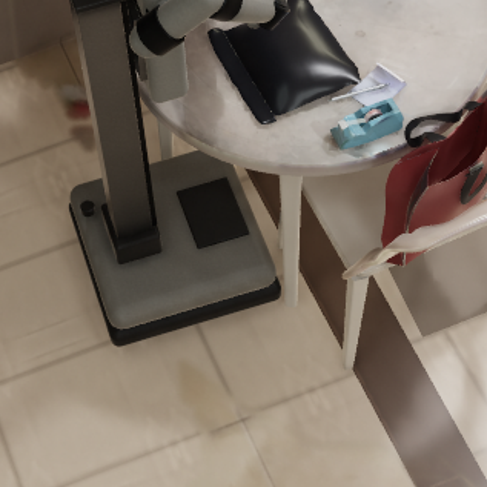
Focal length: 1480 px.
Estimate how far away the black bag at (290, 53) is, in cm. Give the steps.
Real size ≈ 27.7 cm
Edge pixels: (230, 81), (333, 34)
Apparent size = √((333 − 230)² + (81 − 34)²) = 113 px
Depth = focal length × real size ÷ apparent size = 1480 × 27.7 ÷ 113 = 362.8 cm
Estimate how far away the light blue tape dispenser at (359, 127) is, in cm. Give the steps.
Real size ≈ 16.6 cm
Edge pixels: (333, 138), (400, 111)
Apparent size = √((400 − 333)² + (138 − 111)²) = 72 px
Depth = focal length × real size ÷ apparent size = 1480 × 16.6 ÷ 72 = 341.2 cm
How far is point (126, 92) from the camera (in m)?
3.510
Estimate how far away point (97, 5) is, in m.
3.238
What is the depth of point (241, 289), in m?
3.999
